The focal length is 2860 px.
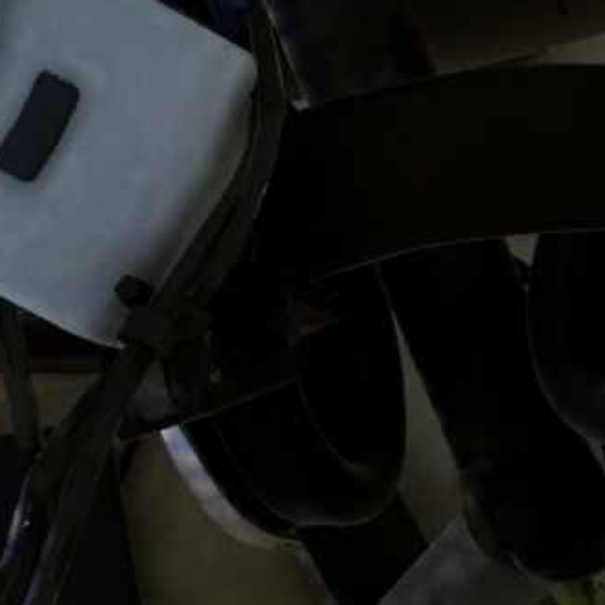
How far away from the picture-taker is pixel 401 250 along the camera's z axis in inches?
28.14

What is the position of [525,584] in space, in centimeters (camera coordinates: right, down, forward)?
(7.3, 9.2, 93.2)

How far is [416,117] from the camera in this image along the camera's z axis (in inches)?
28.25

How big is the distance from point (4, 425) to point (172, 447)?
39.9cm

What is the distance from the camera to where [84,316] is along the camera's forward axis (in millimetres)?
543

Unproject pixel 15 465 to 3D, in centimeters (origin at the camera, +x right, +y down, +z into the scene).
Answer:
(-11.9, 6.7, 118.1)

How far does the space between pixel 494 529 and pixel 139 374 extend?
0.39 m

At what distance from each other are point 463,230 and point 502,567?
0.23 metres

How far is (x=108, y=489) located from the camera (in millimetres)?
1176

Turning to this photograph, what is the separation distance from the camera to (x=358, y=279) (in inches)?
34.85

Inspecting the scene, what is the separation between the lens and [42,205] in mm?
545

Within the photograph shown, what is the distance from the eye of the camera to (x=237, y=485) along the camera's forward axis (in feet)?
2.74

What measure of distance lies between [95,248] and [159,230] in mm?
13

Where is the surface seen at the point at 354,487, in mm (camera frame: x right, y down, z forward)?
(15, 54, 839)

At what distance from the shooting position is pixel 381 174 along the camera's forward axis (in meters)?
0.71

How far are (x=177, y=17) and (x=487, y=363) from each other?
37.4 cm

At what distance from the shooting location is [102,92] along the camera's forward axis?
1.784 feet

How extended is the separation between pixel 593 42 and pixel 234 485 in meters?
0.54
